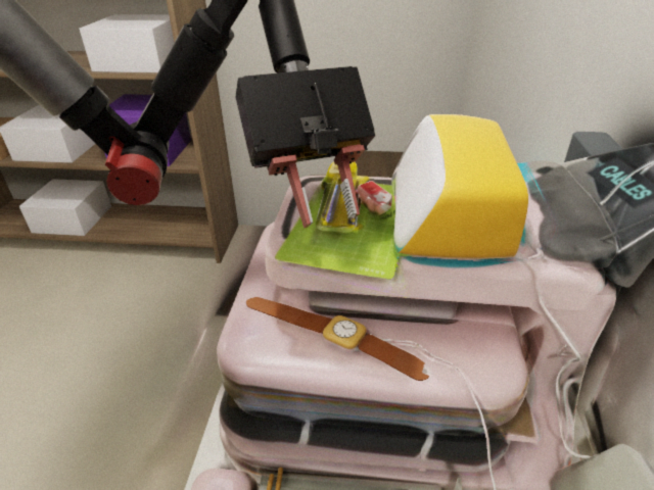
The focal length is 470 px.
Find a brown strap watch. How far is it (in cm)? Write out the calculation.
Location: (331, 332)
Endpoints: (266, 299), (423, 367)
Apparent size = sqrt((423 - 266)^2 + (367 - 299)^2) = 171 px
Real size ≈ 22.9 cm
Distance from the camera = focal length * real size / apparent size = 470 * 22.9 / 171 = 62.9 cm
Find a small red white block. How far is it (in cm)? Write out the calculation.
Location: (368, 194)
Endpoints: (361, 184), (388, 210)
Apparent size = sqrt((388 - 361)^2 + (210 - 184)^2) = 37 px
Real size ≈ 5.2 cm
Distance from the camera = focal length * real size / apparent size = 470 * 5.2 / 37 = 66.1 cm
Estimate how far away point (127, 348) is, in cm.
177.2
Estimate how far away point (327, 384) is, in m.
0.552
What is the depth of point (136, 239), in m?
2.182
